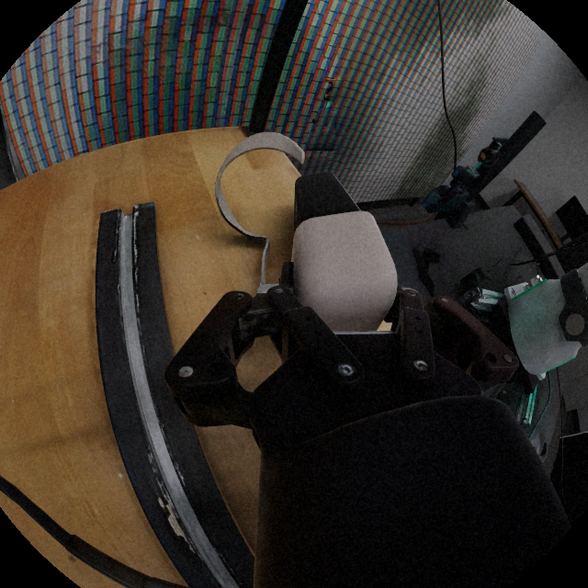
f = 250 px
point <421, 76> or the black channel bar at <123, 312> farther away = Point <421, 76>
true distance the black channel bar at <123, 312> to point <73, 296> = 71 mm
depth of point <219, 103> = 517 mm
nearer of point <168, 441> and point <436, 106> = Point <168, 441>
depth order point <225, 378> vs point <209, 75> - farther = Point <209, 75>
